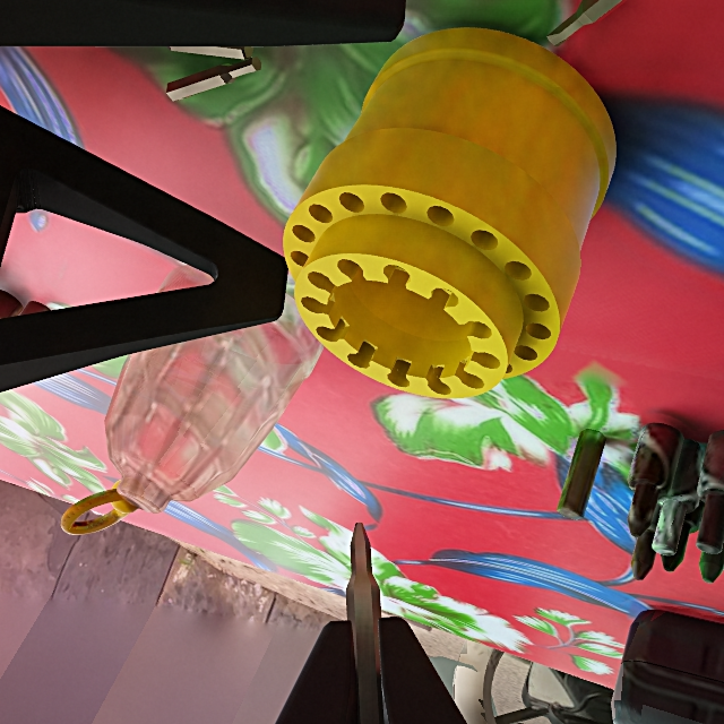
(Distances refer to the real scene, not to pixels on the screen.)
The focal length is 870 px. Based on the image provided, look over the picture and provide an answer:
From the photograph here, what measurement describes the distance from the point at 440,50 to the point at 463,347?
0.168 ft

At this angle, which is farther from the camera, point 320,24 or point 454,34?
point 454,34

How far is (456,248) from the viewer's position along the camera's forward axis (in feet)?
0.433

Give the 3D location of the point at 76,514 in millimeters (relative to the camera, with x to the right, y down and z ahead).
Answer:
(-81, 43, 245)

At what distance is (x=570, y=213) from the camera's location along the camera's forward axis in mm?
143

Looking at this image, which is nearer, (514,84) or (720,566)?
(514,84)

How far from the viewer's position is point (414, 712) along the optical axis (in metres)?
0.079

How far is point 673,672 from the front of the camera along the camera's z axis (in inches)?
12.22

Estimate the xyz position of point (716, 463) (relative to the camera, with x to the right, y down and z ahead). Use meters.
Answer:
(0.089, 0.025, 0.217)

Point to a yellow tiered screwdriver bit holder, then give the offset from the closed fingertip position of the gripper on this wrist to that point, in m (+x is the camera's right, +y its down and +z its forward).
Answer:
(441, 157), offset (0.011, -0.067, 0.025)

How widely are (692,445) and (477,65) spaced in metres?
0.130

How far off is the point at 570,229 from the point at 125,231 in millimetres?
99

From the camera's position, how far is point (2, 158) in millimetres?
183

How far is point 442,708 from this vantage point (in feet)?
0.261

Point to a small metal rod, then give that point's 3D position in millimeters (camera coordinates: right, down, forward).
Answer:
(559, 36), at (32, -53, 142)

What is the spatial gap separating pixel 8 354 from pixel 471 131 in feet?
0.316

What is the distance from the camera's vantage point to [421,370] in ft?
0.512

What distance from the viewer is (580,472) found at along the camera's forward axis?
0.788 ft

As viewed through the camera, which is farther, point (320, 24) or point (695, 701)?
point (695, 701)
